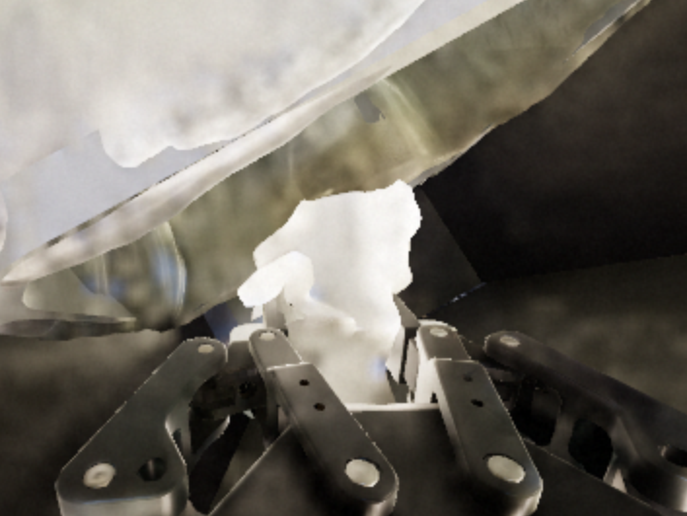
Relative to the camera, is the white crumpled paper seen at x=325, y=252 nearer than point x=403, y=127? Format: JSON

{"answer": true}

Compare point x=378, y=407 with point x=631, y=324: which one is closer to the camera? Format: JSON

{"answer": "point x=378, y=407"}

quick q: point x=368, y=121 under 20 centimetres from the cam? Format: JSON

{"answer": false}

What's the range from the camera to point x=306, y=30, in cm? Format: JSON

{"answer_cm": 13}

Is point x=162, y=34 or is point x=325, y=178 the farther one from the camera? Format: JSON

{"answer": "point x=325, y=178"}

